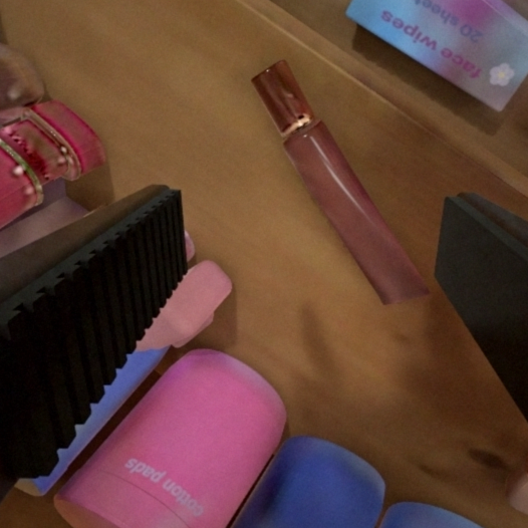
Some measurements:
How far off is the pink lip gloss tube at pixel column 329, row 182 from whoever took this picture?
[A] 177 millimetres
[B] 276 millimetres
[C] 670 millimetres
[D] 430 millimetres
[A] 177 millimetres
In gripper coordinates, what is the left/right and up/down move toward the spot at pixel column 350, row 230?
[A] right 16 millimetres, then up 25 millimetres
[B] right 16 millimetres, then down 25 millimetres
[B] right 16 millimetres, then down 25 millimetres
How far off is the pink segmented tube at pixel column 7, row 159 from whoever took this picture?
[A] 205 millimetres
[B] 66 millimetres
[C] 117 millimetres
[A] 205 millimetres
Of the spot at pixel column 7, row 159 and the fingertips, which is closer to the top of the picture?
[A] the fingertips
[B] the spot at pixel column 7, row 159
[B] the spot at pixel column 7, row 159
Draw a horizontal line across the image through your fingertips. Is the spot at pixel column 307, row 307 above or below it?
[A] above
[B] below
[B] below
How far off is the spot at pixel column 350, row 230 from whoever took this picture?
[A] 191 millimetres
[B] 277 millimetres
[A] 191 millimetres
